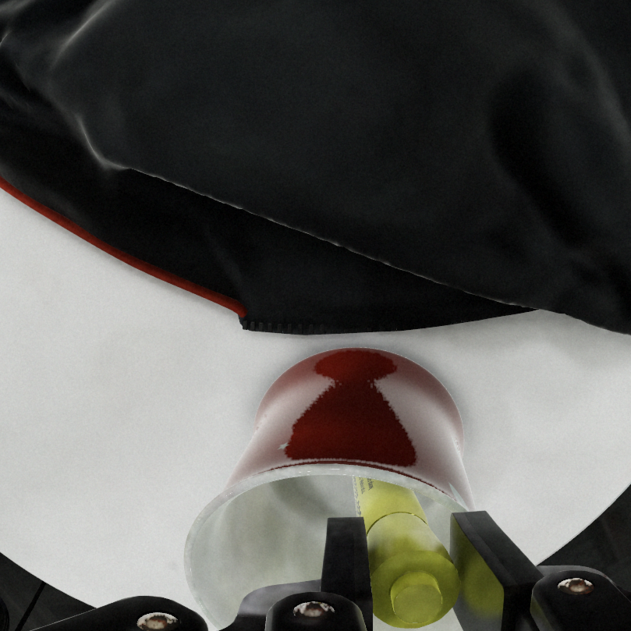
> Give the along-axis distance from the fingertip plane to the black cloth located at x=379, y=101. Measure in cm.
3.0
